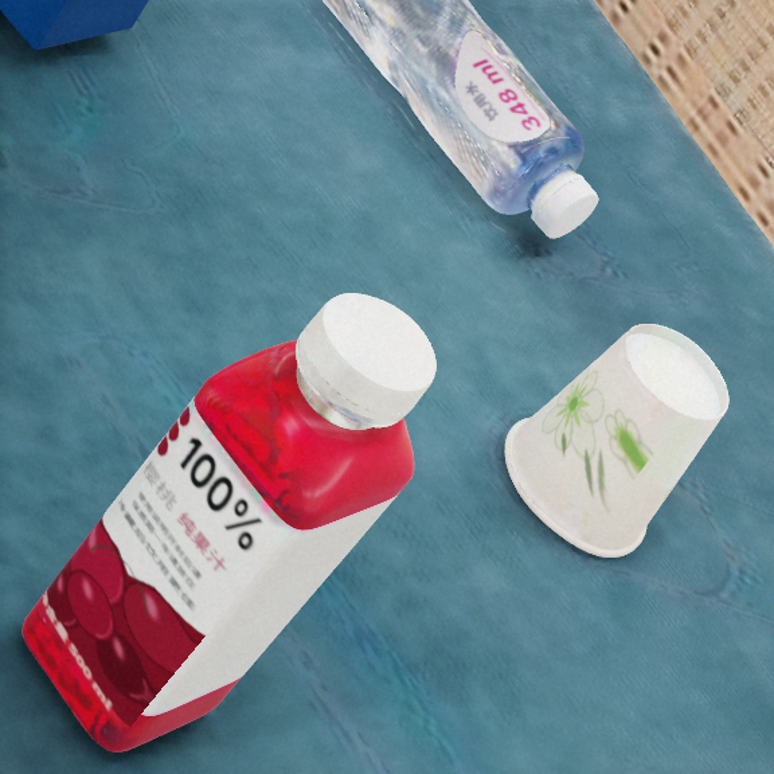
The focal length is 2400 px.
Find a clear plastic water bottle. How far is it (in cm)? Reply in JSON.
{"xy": [527, 151], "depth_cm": 114.7}
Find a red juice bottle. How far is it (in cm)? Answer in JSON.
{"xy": [144, 594], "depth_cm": 79.3}
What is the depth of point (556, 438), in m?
1.037
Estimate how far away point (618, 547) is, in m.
1.056
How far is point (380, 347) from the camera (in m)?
0.745
